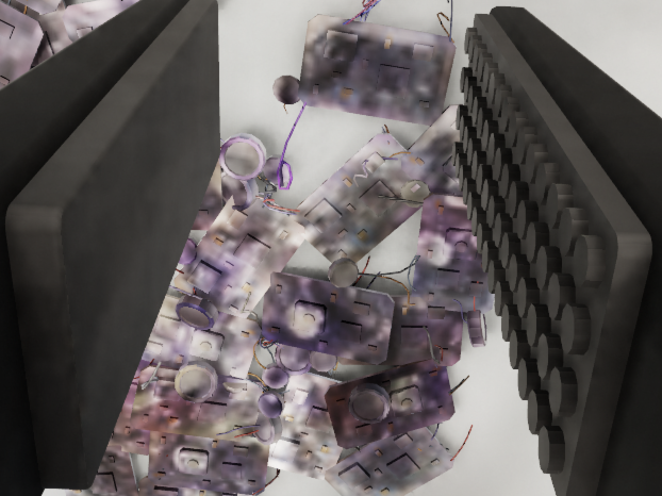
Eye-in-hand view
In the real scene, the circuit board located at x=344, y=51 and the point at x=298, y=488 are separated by 10 centimeters, point to point.
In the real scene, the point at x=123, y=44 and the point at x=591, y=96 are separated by 4 centimeters, point to point.
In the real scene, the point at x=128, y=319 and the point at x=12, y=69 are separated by 9 centimeters, point to point.
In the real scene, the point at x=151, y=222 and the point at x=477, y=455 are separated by 13 centimeters, point to point.
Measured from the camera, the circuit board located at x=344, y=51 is 14 centimeters away.
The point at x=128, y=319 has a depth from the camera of 6 centimeters.
